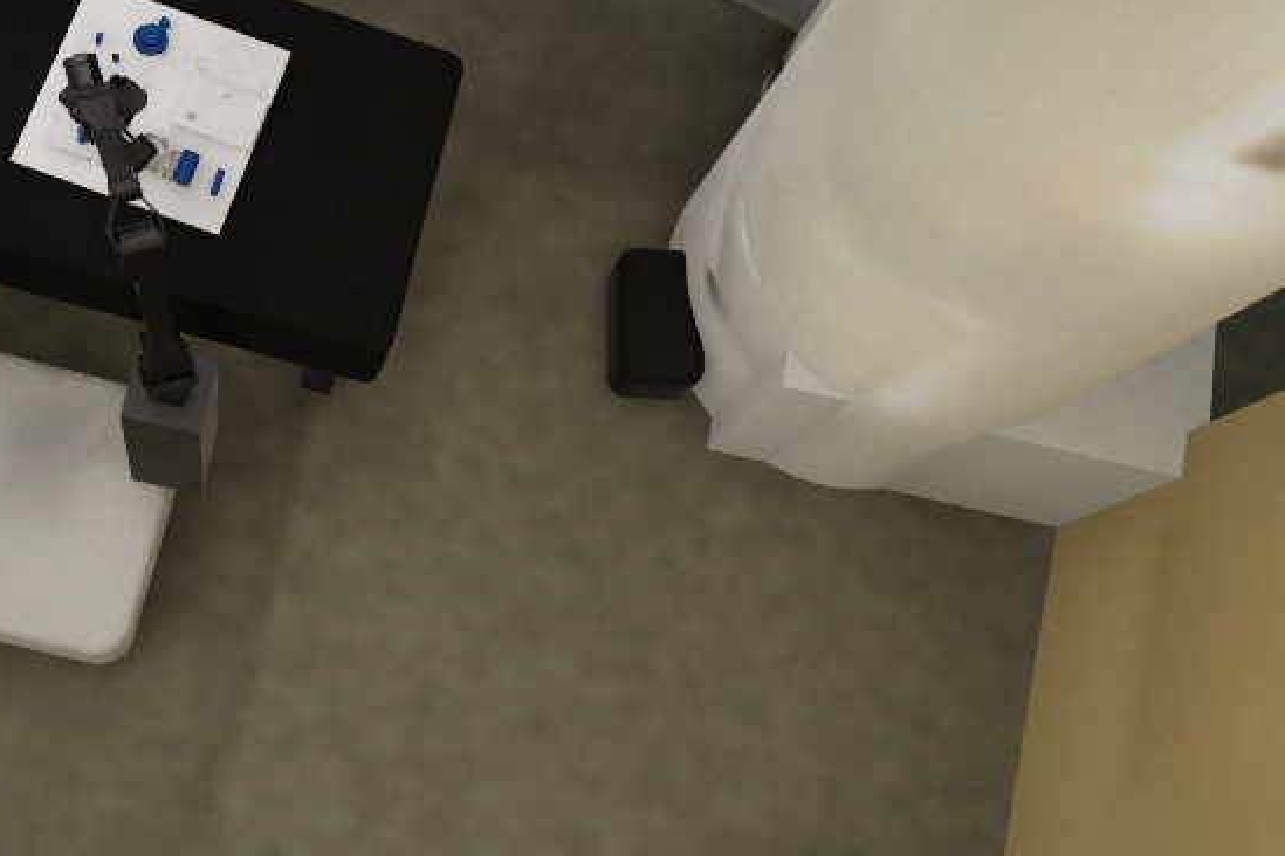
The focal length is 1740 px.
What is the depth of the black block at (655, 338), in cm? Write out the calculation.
Real size ≈ 33.8 cm
Endpoints: (655, 247), (655, 399)
Apparent size = 399 − 247 = 152 px
Distance from the camera = focal length × real size / apparent size = 1740 × 33.8 / 152 = 386.9 cm
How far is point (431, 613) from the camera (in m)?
3.741
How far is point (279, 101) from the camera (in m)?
3.189
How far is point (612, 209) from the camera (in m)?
4.069
